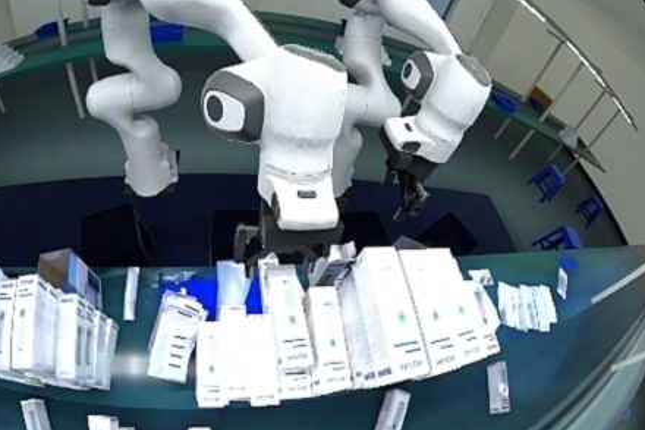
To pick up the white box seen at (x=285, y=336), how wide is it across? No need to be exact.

0.06 m.

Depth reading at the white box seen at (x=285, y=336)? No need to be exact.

0.43 m.

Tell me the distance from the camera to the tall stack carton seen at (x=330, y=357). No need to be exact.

0.43 m.

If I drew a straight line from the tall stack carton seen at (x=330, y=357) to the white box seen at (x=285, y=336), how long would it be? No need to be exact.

0.08 m.

